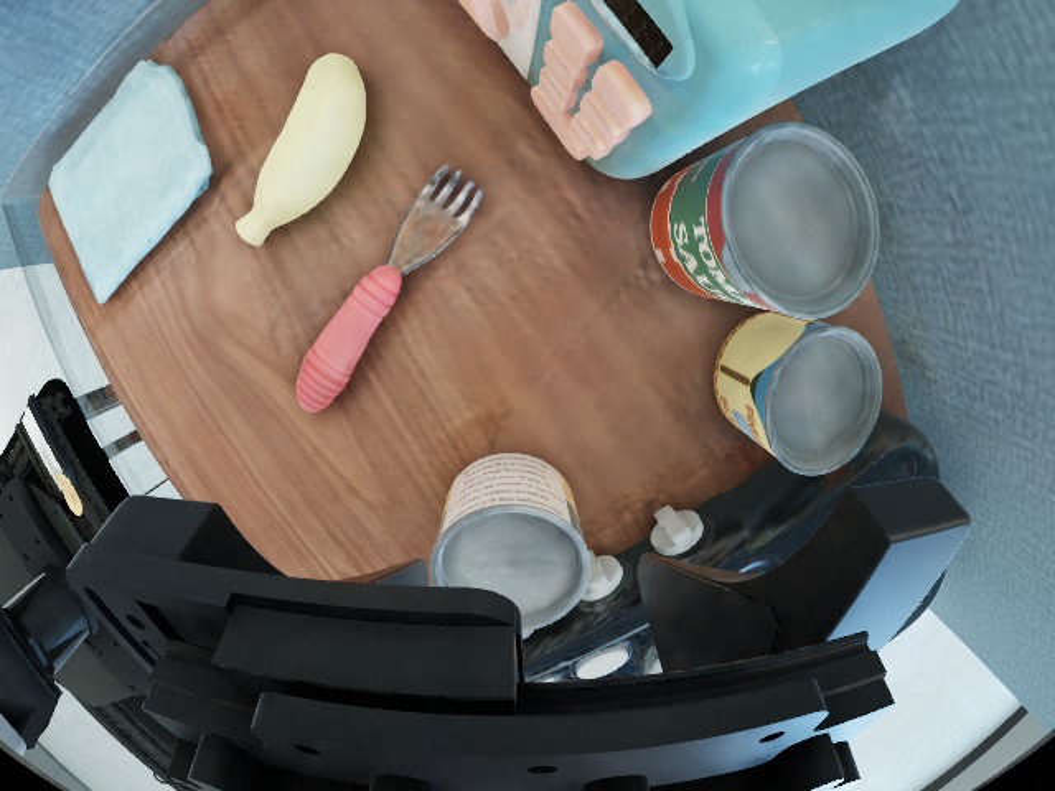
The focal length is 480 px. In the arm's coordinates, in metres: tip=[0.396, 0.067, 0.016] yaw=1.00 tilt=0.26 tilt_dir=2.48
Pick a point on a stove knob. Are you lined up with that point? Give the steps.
Stove knob: at (673, 526)
Going straight down, the gripper lands at: (529, 520)
Error right in the image ≈ 0.070 m
Error up in the image ≈ -0.022 m
Image right, in the arm's axes = (cos(yaw), sin(yaw)) = (cos(1.00), sin(1.00)) = (0.540, 0.841)
Image up, in the arm's axes = (-sin(yaw), cos(yaw)) = (-0.841, 0.540)
Move = error right · image right + error up · image up = 0.070 · (0.540, 0.841) + (-0.022) · (-0.841, 0.540) = (0.056, 0.047) m
Goal = tip + move = (0.396, 0.067) + (0.056, 0.047) = (0.452, 0.114) m
Distance to move = √(0.056² + 0.047²) = 0.073 m
Lined up (within 0.02 m)? 0.073 ≥ 0.02, so no
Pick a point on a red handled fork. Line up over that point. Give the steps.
Red handled fork: at (342, 345)
Going straight down, the gripper lands at: (529, 520)
Error right in the image ≈ -0.080 m
Error up in the image ≈ 0.070 m
Image right, in the arm's axes = (cos(yaw), sin(yaw)) = (cos(1.00), sin(1.00)) = (0.540, 0.841)
Image up, in the arm's axes = (-sin(yaw), cos(yaw)) = (-0.841, 0.540)
Move = error right · image right + error up · image up = -0.080 · (0.540, 0.841) + 0.070 · (-0.841, 0.540) = (-0.102, -0.029) m
Goal = tip + move = (0.396, 0.067) + (-0.102, -0.029) = (0.294, 0.038) m
Distance to move = √((-0.102)² + (-0.029)²) = 0.106 m
Lined up before the move (within 0.02 m)? 0.106 ≥ 0.02, so no
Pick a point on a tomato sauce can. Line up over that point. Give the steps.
Tomato sauce can: at (688, 201)
Going straight down, the gripper lands at: (529, 520)
Error right in the image ≈ 0.060 m
Error up in the image ≈ 0.123 m
Image right, in the arm's axes = (cos(yaw), sin(yaw)) = (cos(1.00), sin(1.00)) = (0.540, 0.841)
Image up, in the arm's axes = (-sin(yaw), cos(yaw)) = (-0.841, 0.540)
Move = error right · image right + error up · image up = 0.060 · (0.540, 0.841) + 0.123 · (-0.841, 0.540) = (-0.071, 0.117) m
Goal = tip + move = (0.396, 0.067) + (-0.071, 0.117) = (0.325, 0.184) m
Distance to move = √((-0.071)² + 0.117²) = 0.137 m
Lined up before the move (within 0.02 m)? 0.137 ≥ 0.02, so no
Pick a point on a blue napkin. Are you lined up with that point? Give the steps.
Blue napkin: at (103, 185)
Going straight down, the gripper lands at: (529, 520)
Error right in the image ≈ -0.234 m
Error up in the image ≈ 0.172 m
Image right, in the arm's axes = (cos(yaw), sin(yaw)) = (cos(1.00), sin(1.00)) = (0.540, 0.841)
Image up, in the arm's axes = (-sin(yaw), cos(yaw)) = (-0.841, 0.540)
Move = error right · image right + error up · image up = -0.234 · (0.540, 0.841) + 0.172 · (-0.841, 0.540) = (-0.271, -0.104) m
Goal = tip + move = (0.396, 0.067) + (-0.271, -0.104) = (0.125, -0.037) m
Distance to move = √((-0.271)² + (-0.104)²) = 0.290 m
Lined up (within 0.02 m)? 0.290 ≥ 0.02, so no
